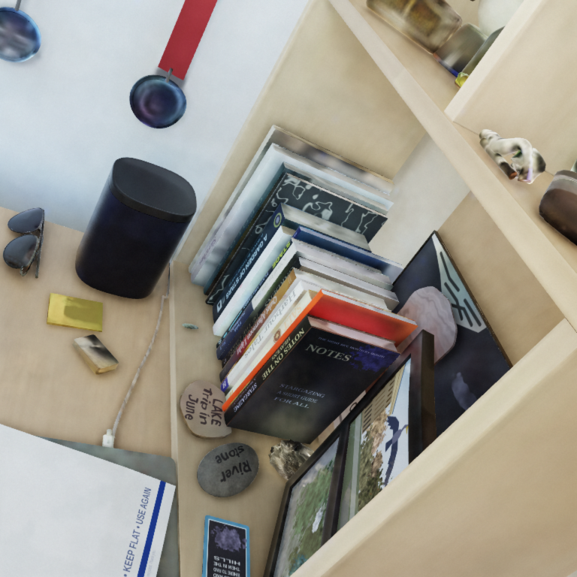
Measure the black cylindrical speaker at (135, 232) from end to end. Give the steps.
Actual size ≈ 19.4 cm
Opposite edges: (110, 293), (163, 167)
Size in pixels = sqrt((163 - 110)^2 + (293 - 167)^2) = 137 px
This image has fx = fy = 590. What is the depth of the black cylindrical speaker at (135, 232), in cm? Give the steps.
Distance = focal length * actual size / size in pixels = 590 * 19.4 / 137 = 83.5 cm
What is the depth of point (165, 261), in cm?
82.8
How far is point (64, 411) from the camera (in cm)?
66.2
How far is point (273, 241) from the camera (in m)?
0.771
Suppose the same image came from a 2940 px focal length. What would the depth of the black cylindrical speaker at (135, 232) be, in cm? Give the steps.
Distance = focal length * actual size / size in pixels = 2940 * 19.4 / 137 = 416.3 cm
